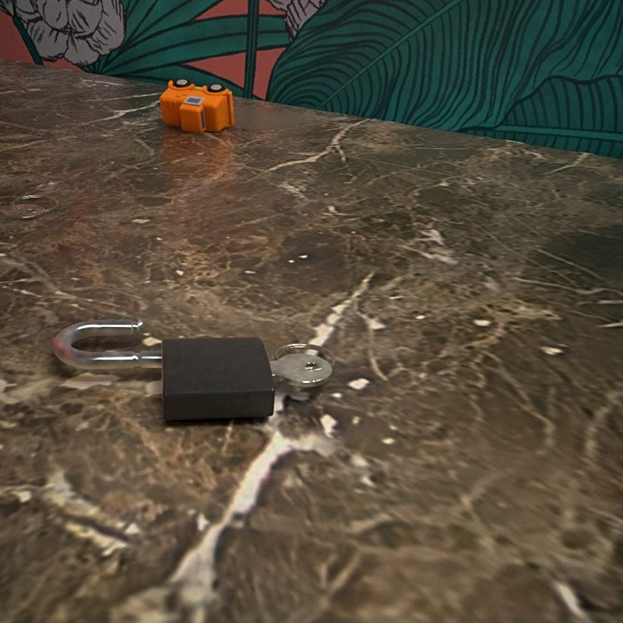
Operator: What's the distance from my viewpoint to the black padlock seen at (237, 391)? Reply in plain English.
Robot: By my estimate, the black padlock seen at (237, 391) is 18.7 centimetres from the camera.
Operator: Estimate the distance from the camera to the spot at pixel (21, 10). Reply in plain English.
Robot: Looking through the camera, the spot at pixel (21, 10) is about 80.2 centimetres away.
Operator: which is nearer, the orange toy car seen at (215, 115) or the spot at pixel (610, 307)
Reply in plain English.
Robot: The nearer to the camera, of the orange toy car seen at (215, 115) and the spot at pixel (610, 307), is the spot at pixel (610, 307).
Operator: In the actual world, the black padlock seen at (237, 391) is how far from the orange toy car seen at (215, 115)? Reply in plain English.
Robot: distance from the black padlock seen at (237, 391) to the orange toy car seen at (215, 115) is roughly 34.3 centimetres
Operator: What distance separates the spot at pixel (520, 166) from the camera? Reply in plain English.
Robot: The spot at pixel (520, 166) has a depth from the camera of 48.4 centimetres.
